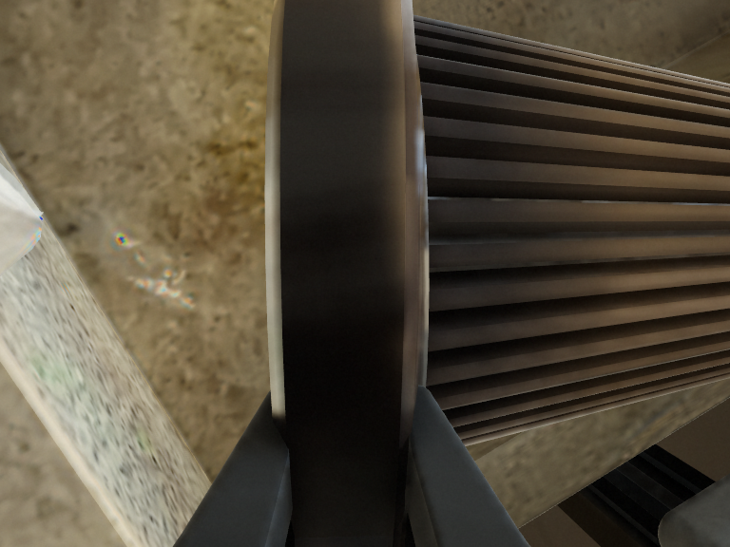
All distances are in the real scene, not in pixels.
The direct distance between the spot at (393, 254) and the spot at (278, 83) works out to 2cm.
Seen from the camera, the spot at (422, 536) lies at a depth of 7cm.
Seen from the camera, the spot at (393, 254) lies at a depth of 7cm.
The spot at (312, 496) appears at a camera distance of 8cm.
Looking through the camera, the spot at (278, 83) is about 7cm away.
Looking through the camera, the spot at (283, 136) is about 7cm away.
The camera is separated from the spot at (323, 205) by 7cm.
